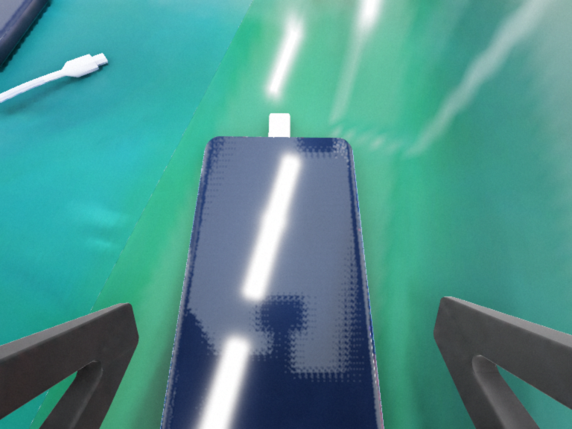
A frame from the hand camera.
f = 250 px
When the phone @ [268, 220] and the white charging cable @ [79, 68] are compared by distance to the camera, the closer is the phone.
The z-distance from the camera to the spot at [341, 266] is 10.2 centimeters.
Seen from the camera, the spot at [83, 159] lies at a depth of 12.9 centimeters.
For the spot at [229, 0] versus the spot at [89, 122], the deeper object is the spot at [229, 0].
The estimated depth of the spot at [240, 406] from the camera is 8.3 centimeters.
The estimated distance from the white charging cable @ [79, 68] to the phone @ [268, 220] is 14.8 centimeters.
The depth of the spot at [316, 342] is 9.1 centimeters.
The Euclidean distance from the spot at [89, 122] to the spot at [229, 0] measures 13.2 centimeters.
